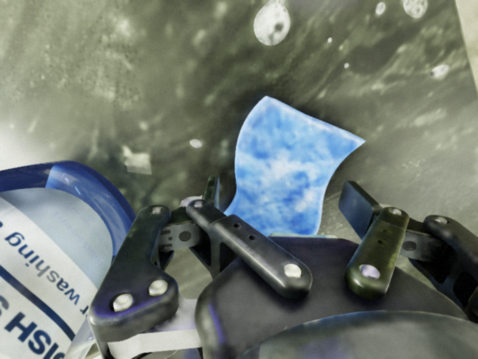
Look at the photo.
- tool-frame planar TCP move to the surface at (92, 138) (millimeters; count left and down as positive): (135, -33)
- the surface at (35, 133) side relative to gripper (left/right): left
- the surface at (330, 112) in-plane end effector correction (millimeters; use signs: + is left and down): (-33, -51)
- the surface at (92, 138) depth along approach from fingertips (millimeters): 6
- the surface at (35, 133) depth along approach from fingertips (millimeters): 6
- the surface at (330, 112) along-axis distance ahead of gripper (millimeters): 5
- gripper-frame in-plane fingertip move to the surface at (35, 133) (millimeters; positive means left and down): (175, -36)
